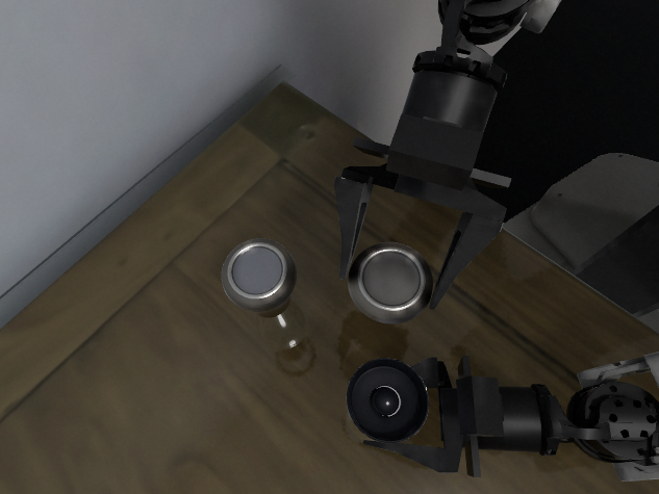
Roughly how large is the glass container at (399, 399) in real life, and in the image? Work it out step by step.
Physical span ≈ 5.9 cm
Edge pixels: (386, 358), (386, 443)
Apparent span = 443 - 358 = 85 px
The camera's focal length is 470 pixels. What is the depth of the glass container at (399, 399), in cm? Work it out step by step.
Distance = focal length · physical span / apparent span = 470 · 5.9 / 85 = 32.6 cm
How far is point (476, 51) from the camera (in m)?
0.28
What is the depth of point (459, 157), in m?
0.23
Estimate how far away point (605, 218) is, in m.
0.97
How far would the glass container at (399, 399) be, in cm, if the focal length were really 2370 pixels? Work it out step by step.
Distance = focal length · physical span / apparent span = 2370 · 5.9 / 85 = 164.5 cm
